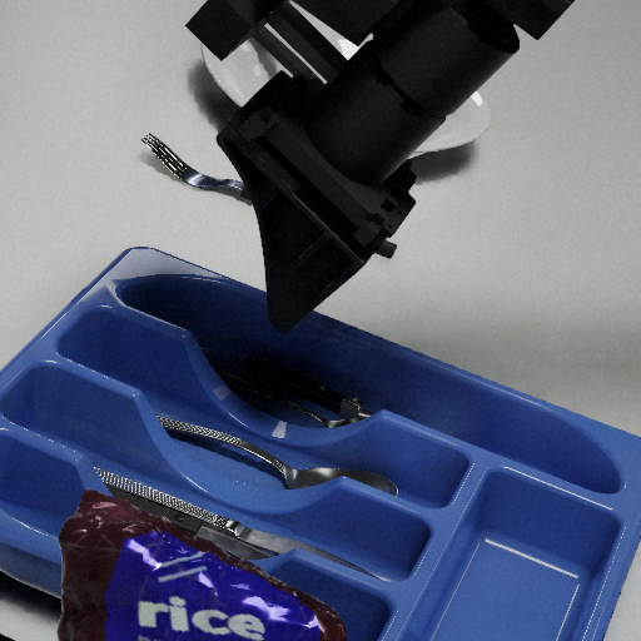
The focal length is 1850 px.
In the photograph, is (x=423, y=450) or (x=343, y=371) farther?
(x=343, y=371)

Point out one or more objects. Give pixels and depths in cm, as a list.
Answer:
- fork [188, 172]: 130.3 cm

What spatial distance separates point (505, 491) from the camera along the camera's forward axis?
3.350ft

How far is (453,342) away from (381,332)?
4.8cm

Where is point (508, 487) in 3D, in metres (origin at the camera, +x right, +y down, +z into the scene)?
(0.104, 0.092, 1.020)

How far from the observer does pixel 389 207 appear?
95.8 centimetres

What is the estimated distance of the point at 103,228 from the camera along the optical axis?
1.224 meters

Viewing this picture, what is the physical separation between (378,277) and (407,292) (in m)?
0.023

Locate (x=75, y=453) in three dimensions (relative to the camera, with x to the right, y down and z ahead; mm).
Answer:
(-125, 68, 948)

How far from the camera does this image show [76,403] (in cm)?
101.3

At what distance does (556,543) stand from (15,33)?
65.1cm

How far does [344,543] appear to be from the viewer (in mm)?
988

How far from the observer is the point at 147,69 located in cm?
142.9

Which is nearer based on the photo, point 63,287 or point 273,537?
point 273,537

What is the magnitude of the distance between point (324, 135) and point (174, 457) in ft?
0.663

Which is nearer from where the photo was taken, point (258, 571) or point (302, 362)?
point (258, 571)

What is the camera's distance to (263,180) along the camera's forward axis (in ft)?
3.135

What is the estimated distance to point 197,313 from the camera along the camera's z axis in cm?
111.9
